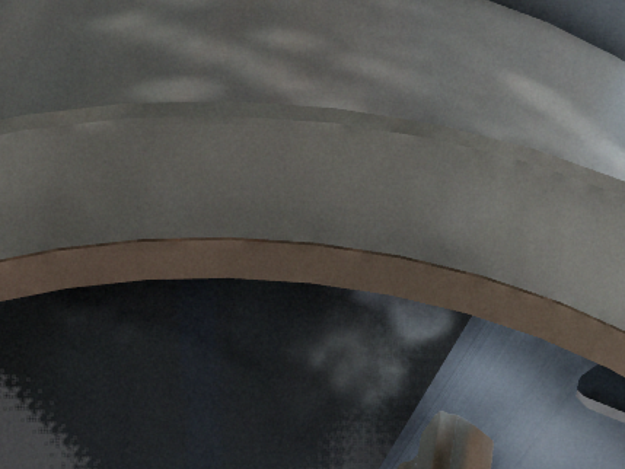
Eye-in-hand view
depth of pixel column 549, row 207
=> ~7.4 centimeters
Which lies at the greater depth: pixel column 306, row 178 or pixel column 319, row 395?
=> pixel column 319, row 395
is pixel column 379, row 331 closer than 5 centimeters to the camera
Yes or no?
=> no
